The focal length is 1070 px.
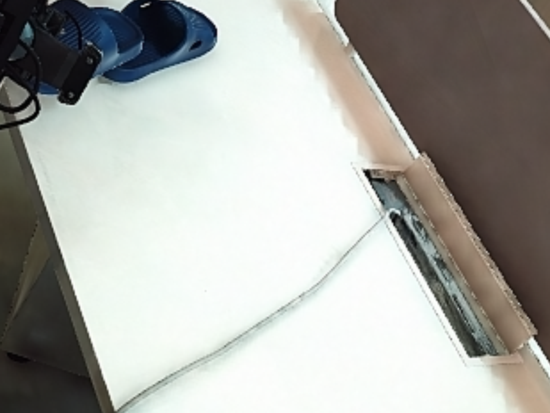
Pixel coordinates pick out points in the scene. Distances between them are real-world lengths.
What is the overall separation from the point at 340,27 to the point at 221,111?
1.589ft

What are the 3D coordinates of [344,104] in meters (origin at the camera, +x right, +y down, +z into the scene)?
(0.120, -0.177, 1.838)

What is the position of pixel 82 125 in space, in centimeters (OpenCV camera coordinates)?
(-25.4, -10.9, 146.1)

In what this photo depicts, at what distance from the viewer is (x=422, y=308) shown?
5.044 feet

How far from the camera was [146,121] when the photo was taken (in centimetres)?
153.4

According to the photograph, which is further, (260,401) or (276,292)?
(276,292)

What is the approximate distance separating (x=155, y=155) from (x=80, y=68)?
24.7 centimetres

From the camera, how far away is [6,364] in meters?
2.087

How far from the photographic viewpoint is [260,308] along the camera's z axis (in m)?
1.375

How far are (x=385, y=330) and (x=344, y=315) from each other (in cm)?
6.5

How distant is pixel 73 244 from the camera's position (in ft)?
4.263

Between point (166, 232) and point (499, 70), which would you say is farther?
point (499, 70)

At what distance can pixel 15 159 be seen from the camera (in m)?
2.486

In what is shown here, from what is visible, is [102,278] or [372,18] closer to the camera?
[102,278]

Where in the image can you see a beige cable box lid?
(424, 196)

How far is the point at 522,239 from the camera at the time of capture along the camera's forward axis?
1604 millimetres

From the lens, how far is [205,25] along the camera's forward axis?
66.69 inches

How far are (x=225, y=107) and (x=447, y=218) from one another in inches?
15.38
